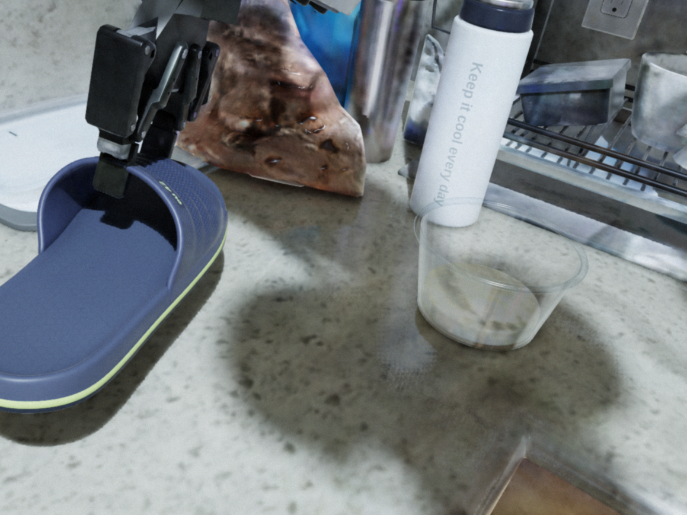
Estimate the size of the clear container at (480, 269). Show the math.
Actual size ≈ 12.2 cm
Edges: (418, 274), (586, 274)
Size in the image = 586 - 418 = 168 px
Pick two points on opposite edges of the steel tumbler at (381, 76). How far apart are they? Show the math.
Actual size ≈ 6.8 cm
Edges: (349, 71), (409, 81)
Size in the image = √((409 - 349)² + (81 - 71)²) = 61 px
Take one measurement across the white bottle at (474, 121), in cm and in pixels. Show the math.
Actual size ≈ 7.0 cm
Edges: (431, 111), (504, 129)
Size in the image = √((504 - 431)² + (129 - 111)²) = 75 px
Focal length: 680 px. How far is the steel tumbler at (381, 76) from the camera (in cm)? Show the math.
Depth = focal length · actual size / size in the image = 680 · 6.8 / 61 = 75.8 cm
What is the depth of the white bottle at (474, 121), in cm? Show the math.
Depth = focal length · actual size / size in the image = 680 · 7.0 / 75 = 63.5 cm
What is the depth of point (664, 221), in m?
0.755
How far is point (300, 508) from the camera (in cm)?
37.8
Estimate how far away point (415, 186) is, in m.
0.698
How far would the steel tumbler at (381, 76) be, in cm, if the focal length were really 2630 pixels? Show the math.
Depth = focal length · actual size / size in the image = 2630 · 6.8 / 61 = 293.2 cm
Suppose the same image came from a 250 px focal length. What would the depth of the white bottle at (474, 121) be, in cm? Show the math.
Depth = focal length · actual size / size in the image = 250 · 7.0 / 75 = 23.3 cm
